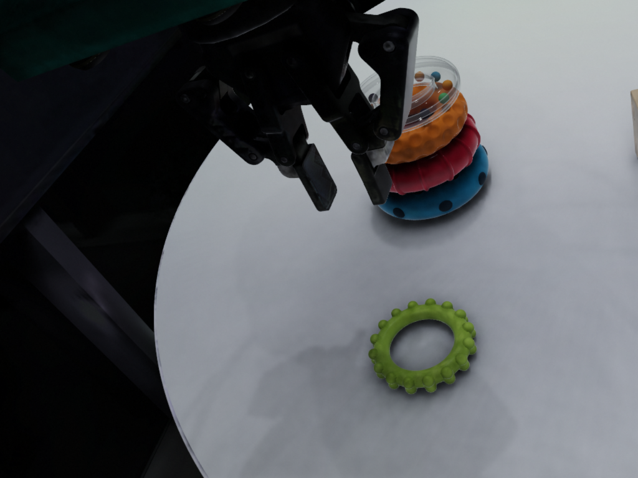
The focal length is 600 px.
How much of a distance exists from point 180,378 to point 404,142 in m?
0.239

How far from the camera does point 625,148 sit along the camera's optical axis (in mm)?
445

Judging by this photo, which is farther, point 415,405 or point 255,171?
point 255,171

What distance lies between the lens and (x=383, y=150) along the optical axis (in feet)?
1.058

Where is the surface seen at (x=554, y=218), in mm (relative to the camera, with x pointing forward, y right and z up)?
(421, 165, 15)

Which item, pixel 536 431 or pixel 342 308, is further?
pixel 342 308

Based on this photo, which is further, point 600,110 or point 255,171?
point 255,171

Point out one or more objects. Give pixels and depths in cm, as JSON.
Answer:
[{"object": "green ring", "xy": [452, 317], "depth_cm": 37.7}]

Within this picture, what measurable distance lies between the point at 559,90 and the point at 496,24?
178mm

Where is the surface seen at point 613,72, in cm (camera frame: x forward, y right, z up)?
(52.0, 25.5, 14.4)

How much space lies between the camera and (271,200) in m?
0.584

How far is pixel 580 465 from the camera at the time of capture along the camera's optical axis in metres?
0.293

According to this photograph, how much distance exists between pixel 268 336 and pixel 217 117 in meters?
0.179

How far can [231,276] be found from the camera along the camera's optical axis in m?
0.518

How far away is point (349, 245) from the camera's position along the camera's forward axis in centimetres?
48.7

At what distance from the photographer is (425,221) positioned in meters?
0.472

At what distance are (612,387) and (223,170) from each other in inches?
18.31

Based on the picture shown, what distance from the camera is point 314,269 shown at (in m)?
0.481
